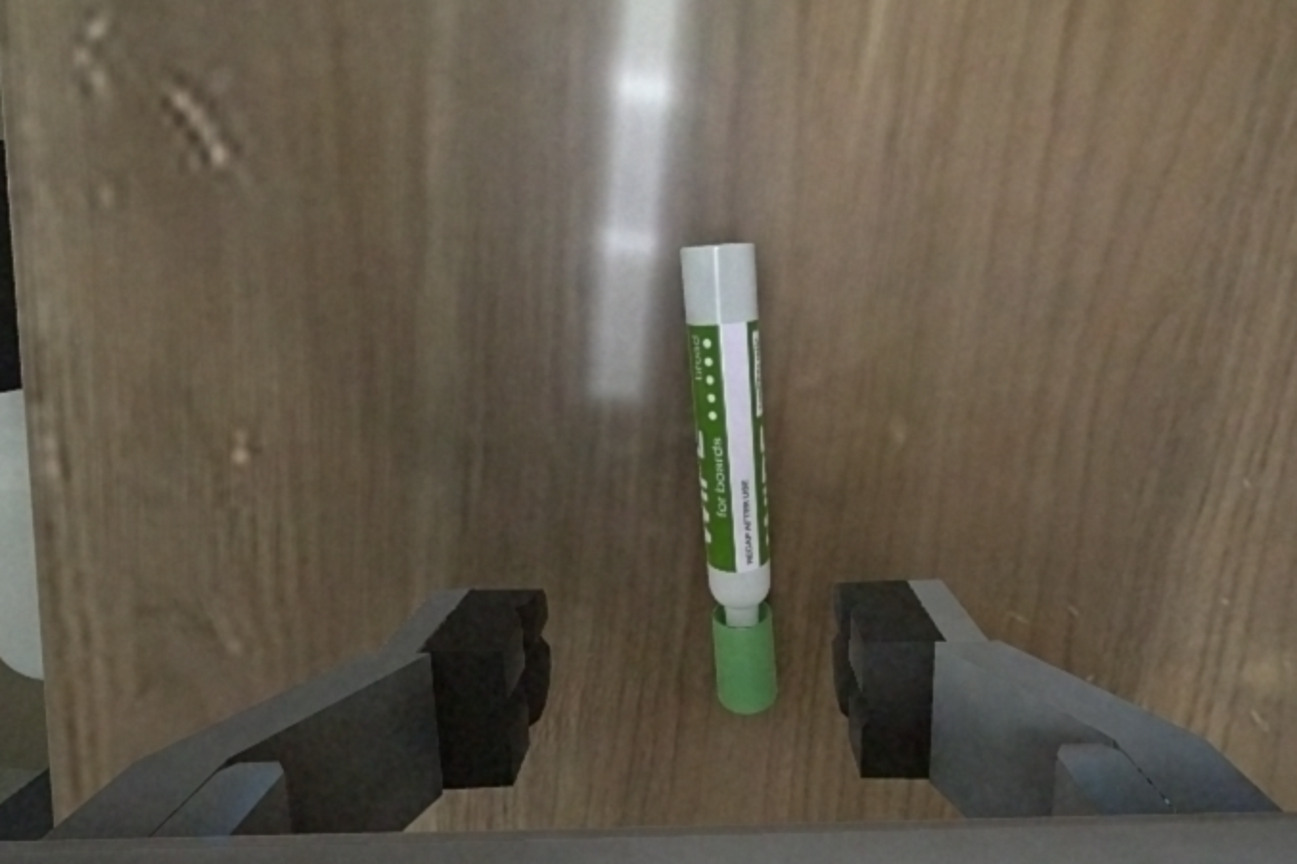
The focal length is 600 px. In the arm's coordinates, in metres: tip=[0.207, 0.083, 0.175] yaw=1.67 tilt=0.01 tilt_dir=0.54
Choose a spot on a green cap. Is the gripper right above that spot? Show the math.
Green cap: at (738, 694)
Where the gripper would land: (700, 462)
Gap right in the picture ~ 0.009 m
Gap up in the picture ~ -0.059 m
Picture right, in the arm's axes = (cos(yaw), sin(yaw)) = (cos(1.67), sin(1.67)) = (-0.099, 0.995)
Picture up, in the arm's axes = (-sin(yaw), cos(yaw)) = (-0.995, -0.099)
Move = gap right * picture right + gap up * picture up = 0.009 * (-0.099, 0.995) + (-0.059) * (-0.995, -0.099) = (0.058, 0.015) m
Target = tip + move = (0.207, 0.083) + (0.058, 0.015) = (0.265, 0.098) m
Length of the move = sqrt(0.058**2 + 0.015**2) = 0.060 m
Lined up (within 0.02 m)? 0.060 >= 0.02, so no
